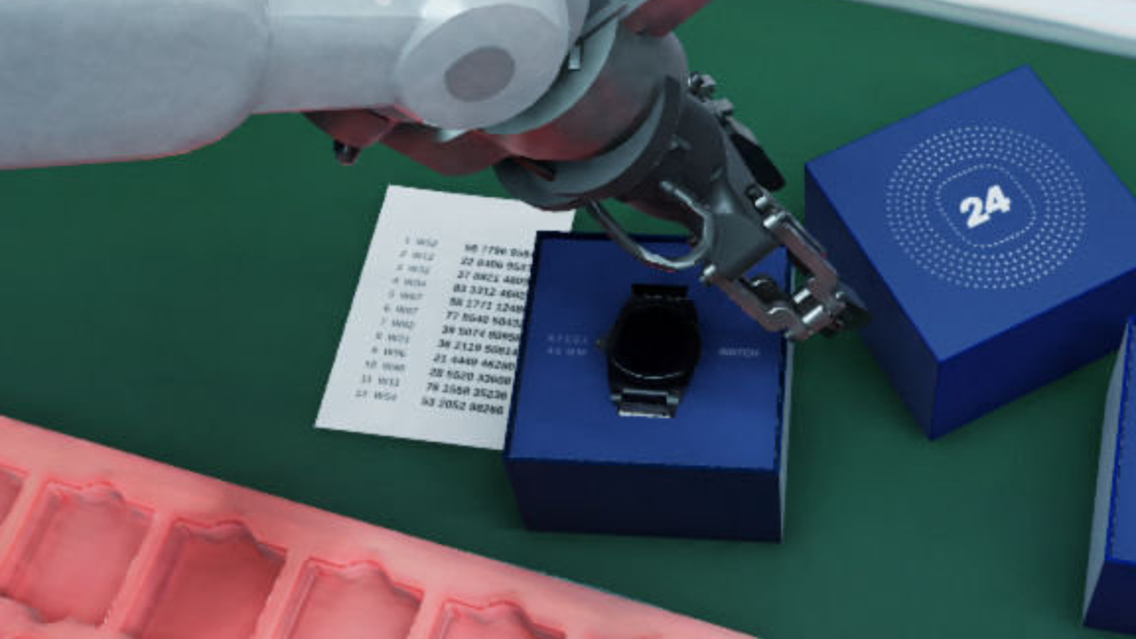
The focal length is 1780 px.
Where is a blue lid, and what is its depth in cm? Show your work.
Pixel: (985, 292)
Edge pixels: (925, 109), (1059, 378)
Apparent size = sqrt((1059 - 925)**2 + (378 - 109)**2) = 301 px
True size ~ 14.5 cm
Depth = focal length * true size / apparent size = 1780 * 14.5 / 301 = 85.7 cm
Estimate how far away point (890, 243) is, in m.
0.821
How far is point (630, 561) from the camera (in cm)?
82.6
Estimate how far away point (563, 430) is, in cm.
78.3
